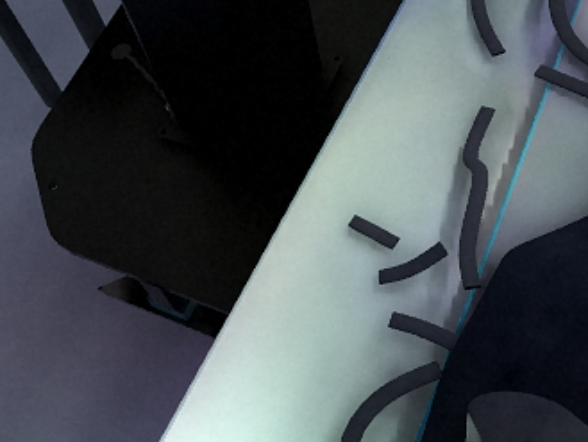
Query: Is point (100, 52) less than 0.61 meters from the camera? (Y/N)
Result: N
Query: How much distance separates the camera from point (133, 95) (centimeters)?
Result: It's about 101.7 centimeters away.
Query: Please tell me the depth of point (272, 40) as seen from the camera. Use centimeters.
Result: I'd say 81.1 centimeters.
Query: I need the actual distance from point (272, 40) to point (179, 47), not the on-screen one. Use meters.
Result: Somewhere around 0.095 meters.
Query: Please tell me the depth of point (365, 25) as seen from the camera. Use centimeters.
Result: 101.1 centimeters, roughly.
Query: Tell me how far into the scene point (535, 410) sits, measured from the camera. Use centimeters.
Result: That's 17.6 centimeters.
